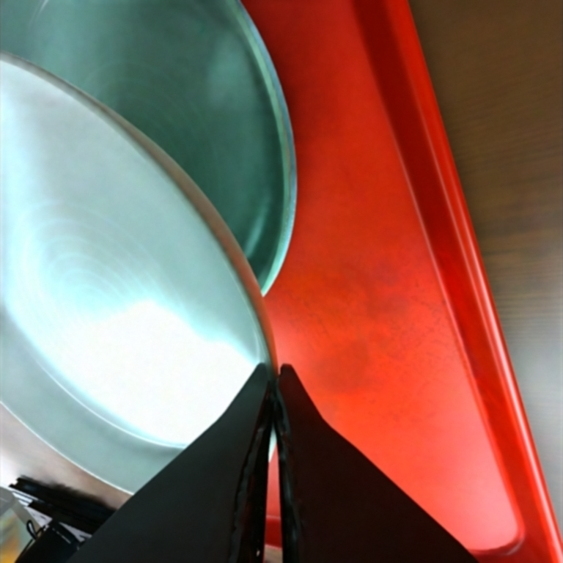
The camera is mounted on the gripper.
Query: What's the camera's distance to the surface at (523, 556)?
Result: 17.5 cm
Query: Next, the distance between the surface at (135, 275) and the surface at (126, 534).
Result: 9.2 cm
Query: please estimate depth for the surface at (477, 454)
Result: 16.4 cm
Query: The surface at (126, 534) is it farther from camera than the surface at (508, 339)? Yes or no?
Result: No
Query: Is the surface at (135, 275) more in the foreground than the surface at (367, 477)? Yes or no?
Result: No
Query: What's the distance from my viewpoint to the surface at (399, 458)?
Result: 18.7 cm
